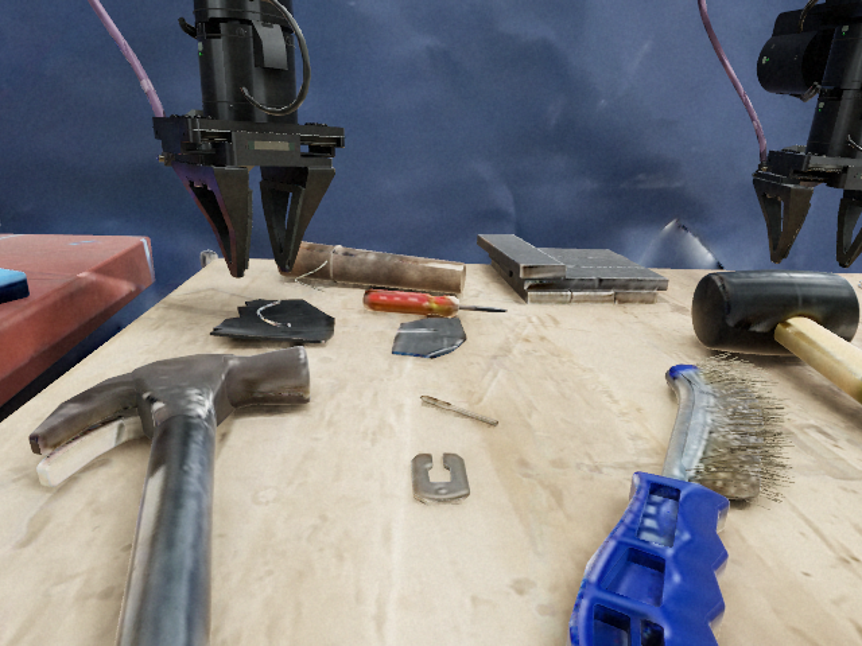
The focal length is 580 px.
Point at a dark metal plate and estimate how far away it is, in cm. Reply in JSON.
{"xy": [589, 276], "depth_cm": 52.4}
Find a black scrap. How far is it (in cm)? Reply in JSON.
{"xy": [251, 323], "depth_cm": 41.5}
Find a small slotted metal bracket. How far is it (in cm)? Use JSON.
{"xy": [458, 478], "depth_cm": 24.7}
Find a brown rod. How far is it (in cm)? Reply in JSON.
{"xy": [311, 259], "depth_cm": 52.4}
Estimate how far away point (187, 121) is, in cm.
32.2
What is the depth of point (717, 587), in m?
0.179
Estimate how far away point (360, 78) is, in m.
0.621
